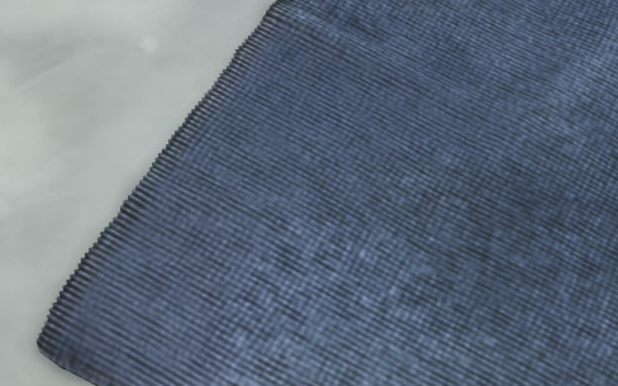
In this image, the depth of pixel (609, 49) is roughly 47.6 centimeters.
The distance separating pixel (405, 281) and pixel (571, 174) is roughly 10.4 centimeters.
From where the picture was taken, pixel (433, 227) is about 41.4 centimeters away.
